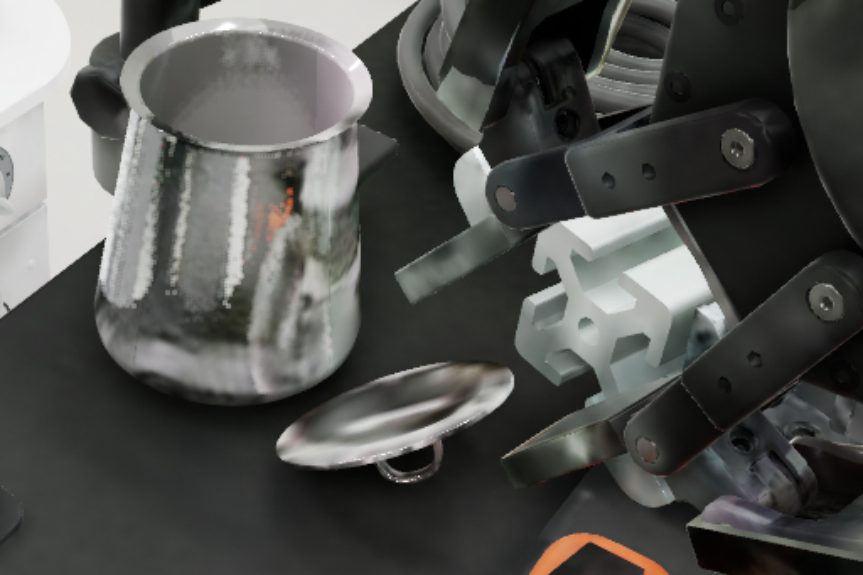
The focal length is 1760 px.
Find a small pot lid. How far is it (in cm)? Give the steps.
Position in the image: (413, 410)
Edge pixels: (285, 464), (507, 397)
Size in pixels = sqrt((507 - 285)**2 + (464 - 397)**2) = 232 px
Real size ~ 4.8 cm
Depth = focal length * real size / size in pixels = 1760 * 4.8 / 232 = 36.4 cm
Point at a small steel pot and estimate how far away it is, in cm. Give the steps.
Position in the image: (194, 208)
Edge pixels: (223, 406), (241, 17)
Size in pixels = sqrt((241 - 223)**2 + (406 - 17)**2) = 389 px
Real size ~ 8.7 cm
Depth = focal length * real size / size in pixels = 1760 * 8.7 / 389 = 39.4 cm
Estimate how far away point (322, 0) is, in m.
2.019
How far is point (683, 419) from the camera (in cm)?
29.4
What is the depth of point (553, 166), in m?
0.291
